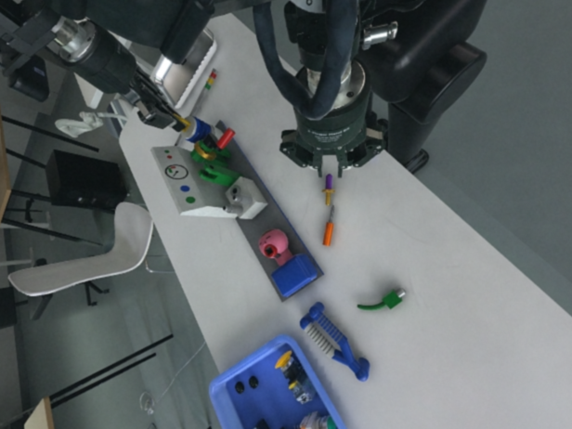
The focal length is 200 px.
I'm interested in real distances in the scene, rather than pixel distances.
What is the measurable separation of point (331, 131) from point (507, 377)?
0.384 metres

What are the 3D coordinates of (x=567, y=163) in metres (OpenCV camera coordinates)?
(1.031, -0.186, 0.726)

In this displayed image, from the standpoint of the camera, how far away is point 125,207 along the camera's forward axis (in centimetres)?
134.4

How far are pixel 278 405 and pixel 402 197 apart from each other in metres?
0.472

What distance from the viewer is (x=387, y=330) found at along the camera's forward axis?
323 millimetres

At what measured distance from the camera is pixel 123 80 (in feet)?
0.968

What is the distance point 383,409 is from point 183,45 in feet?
1.606

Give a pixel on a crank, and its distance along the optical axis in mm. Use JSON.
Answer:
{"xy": [210, 143], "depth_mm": 418}

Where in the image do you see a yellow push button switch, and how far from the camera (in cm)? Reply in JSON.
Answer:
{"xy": [287, 363], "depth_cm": 36.7}

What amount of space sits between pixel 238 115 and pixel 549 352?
25.96 inches

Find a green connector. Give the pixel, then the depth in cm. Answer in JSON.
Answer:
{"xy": [393, 295], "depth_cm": 30.8}

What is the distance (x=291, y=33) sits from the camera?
0.207 meters

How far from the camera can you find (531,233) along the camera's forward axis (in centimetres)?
76.0

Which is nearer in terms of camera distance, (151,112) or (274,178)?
(151,112)

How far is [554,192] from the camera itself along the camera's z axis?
0.737 meters

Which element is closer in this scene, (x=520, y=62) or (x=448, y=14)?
(x=448, y=14)

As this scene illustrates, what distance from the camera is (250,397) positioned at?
43.9cm

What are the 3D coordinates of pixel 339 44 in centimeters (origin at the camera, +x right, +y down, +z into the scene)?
(2.2, -7.2, 8.5)

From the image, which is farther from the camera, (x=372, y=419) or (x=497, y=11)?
(x=497, y=11)

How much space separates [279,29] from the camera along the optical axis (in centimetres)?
136.9
